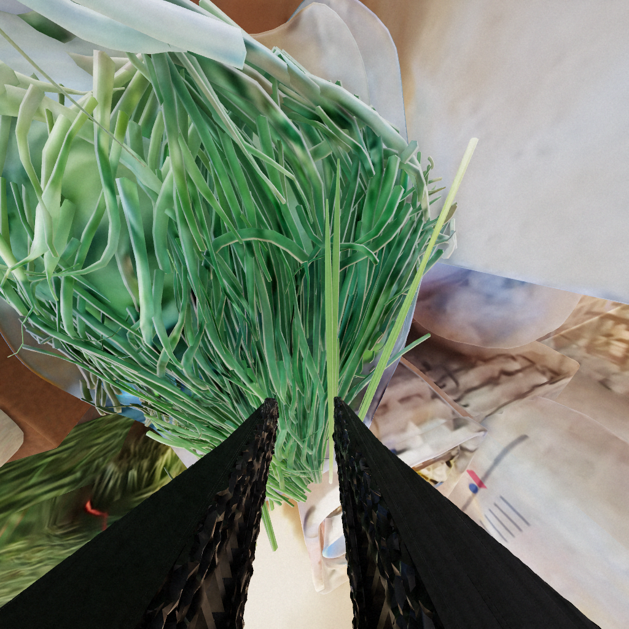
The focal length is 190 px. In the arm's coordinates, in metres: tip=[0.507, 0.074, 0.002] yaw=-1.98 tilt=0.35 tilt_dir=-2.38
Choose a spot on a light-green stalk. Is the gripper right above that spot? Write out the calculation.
Light-green stalk: at (394, 334)
Where the gripper would land: (278, 330)
Error right in the picture ≈ 0.104 m
Error up in the picture ≈ -0.011 m
Picture right, in the arm's axes = (cos(yaw), sin(yaw)) = (cos(-1.98), sin(-1.98)) = (-0.398, -0.917)
Picture up, in the arm's axes = (-sin(yaw), cos(yaw)) = (0.917, -0.398)
Move = error right × picture right + error up × picture up = 0.104 × (-0.398, -0.917) + (-0.011) × (0.917, -0.398) = (-0.051, -0.091) m
Target = tip + move = (0.507, 0.074) + (-0.051, -0.091) = (0.456, -0.017) m
Length of the move = √((-0.051)² + (-0.091)²) = 0.104 m
Lined up (within 0.02 m)? 0.104 ≥ 0.02, so no
